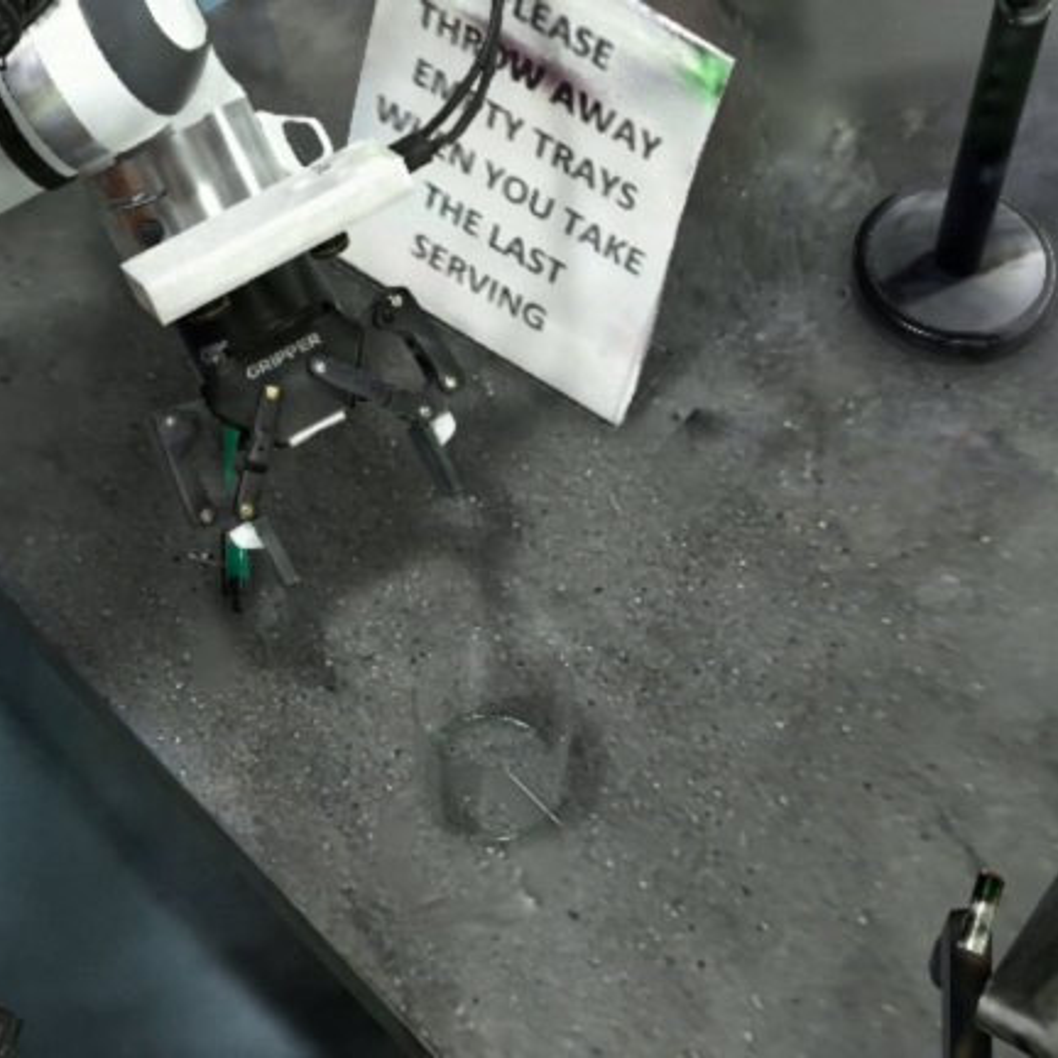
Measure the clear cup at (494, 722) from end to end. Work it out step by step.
True size ≈ 11.4 cm
Edges: (494, 625), (494, 844)
Size in pixels = 844 − 625 = 219 px
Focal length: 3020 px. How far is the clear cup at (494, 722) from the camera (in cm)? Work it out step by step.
Distance = focal length × true size / size in pixels = 3020 × 11.4 / 219 = 157.2 cm
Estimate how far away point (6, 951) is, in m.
1.891
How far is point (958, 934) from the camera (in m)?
1.223
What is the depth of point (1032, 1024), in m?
1.094
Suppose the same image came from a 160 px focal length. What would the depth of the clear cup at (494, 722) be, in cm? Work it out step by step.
Distance = focal length × true size / size in pixels = 160 × 11.4 / 219 = 8.3 cm
